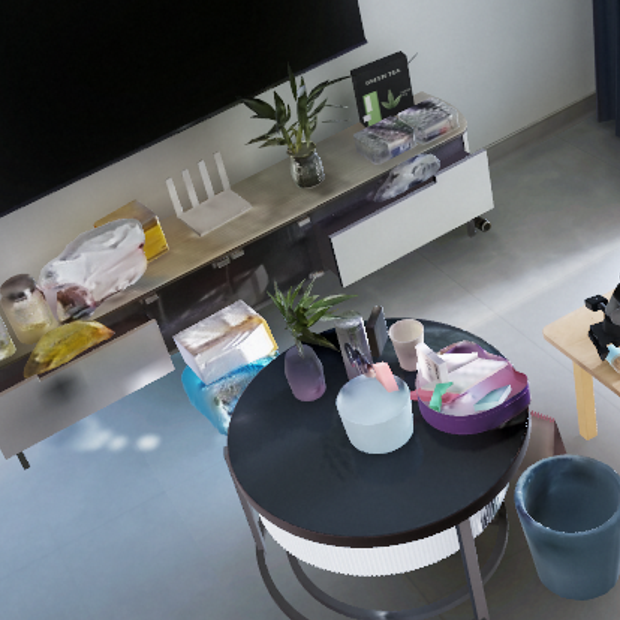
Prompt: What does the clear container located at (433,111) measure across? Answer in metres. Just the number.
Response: 0.16

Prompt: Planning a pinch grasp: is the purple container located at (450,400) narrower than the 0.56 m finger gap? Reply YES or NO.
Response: YES.

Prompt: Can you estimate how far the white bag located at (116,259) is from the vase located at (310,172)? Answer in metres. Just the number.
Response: 0.71

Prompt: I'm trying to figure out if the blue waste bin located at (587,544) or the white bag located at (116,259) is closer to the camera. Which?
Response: blue waste bin

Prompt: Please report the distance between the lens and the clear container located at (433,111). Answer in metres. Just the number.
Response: 3.56

